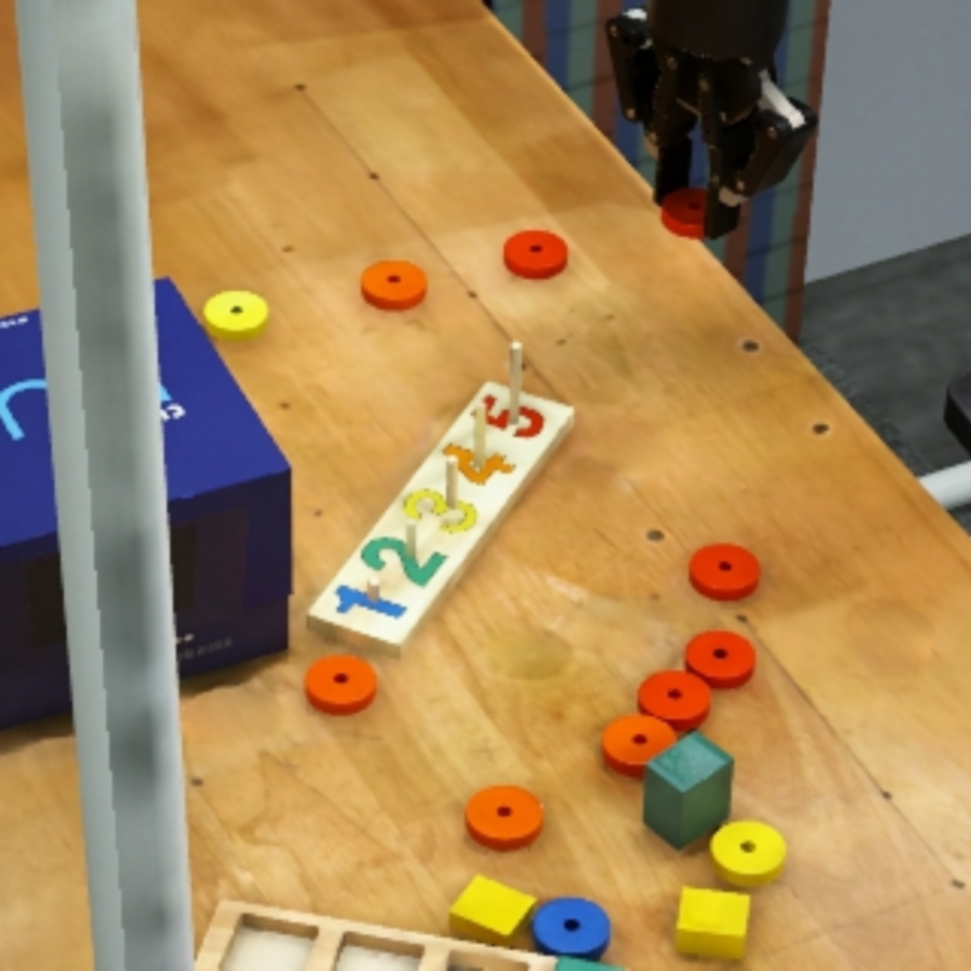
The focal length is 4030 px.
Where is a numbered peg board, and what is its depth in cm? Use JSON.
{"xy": [502, 456], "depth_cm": 216.4}
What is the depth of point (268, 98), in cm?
243.5
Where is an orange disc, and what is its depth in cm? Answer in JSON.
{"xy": [350, 687], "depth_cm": 202.4}
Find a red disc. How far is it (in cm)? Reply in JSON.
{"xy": [720, 653], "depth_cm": 205.7}
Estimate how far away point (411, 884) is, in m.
1.933
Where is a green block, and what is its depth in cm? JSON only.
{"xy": [678, 778], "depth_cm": 193.5}
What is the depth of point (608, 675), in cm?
205.1
